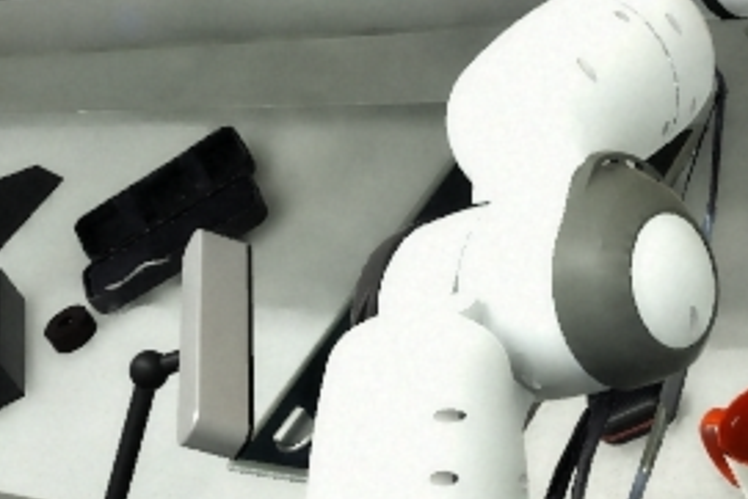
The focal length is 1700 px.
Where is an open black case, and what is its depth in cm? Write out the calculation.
Position in the image: (120, 246)
Endpoints: (83, 270), (256, 166)
Size in the image = sqrt((256 - 83)**2 + (270 - 166)**2) = 202 px
Real size ~ 23.3 cm
Depth = focal length * real size / size in the image = 1700 * 23.3 / 202 = 196.1 cm
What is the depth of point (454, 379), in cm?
81.6
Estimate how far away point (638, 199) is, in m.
0.863
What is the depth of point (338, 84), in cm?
208.5
